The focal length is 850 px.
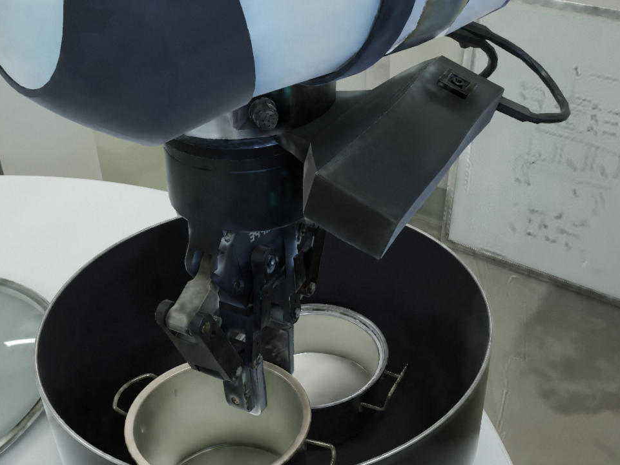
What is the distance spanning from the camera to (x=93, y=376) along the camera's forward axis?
0.53m

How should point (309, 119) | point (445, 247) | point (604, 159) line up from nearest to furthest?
point (309, 119) < point (445, 247) < point (604, 159)

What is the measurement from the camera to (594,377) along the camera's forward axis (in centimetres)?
160.9

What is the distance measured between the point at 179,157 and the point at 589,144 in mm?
1486

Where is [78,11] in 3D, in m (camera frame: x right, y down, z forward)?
(-0.052, -0.049, 0.190)

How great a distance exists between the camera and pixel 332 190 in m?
0.31

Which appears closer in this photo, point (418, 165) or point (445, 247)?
point (418, 165)

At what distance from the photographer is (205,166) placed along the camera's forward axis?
0.37m

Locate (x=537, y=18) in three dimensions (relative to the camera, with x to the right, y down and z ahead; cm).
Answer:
(45.5, -42.9, 169.3)

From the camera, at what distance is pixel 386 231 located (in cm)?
31.1

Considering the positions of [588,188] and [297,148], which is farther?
[588,188]

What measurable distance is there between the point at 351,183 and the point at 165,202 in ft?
1.61

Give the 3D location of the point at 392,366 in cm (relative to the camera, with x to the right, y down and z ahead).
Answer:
(5.5, 9.0, 57.0)

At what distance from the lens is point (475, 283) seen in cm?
48.0

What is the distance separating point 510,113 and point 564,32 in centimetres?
136.3

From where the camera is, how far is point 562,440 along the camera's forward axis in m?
1.48

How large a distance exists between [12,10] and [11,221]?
59.8 cm

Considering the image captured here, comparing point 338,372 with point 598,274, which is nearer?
point 338,372

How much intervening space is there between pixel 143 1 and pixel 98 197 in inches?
24.74

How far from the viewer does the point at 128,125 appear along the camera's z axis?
0.22m

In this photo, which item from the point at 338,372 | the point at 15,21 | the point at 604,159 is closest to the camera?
the point at 15,21

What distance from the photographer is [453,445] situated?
407 mm

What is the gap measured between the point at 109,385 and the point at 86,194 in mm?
303
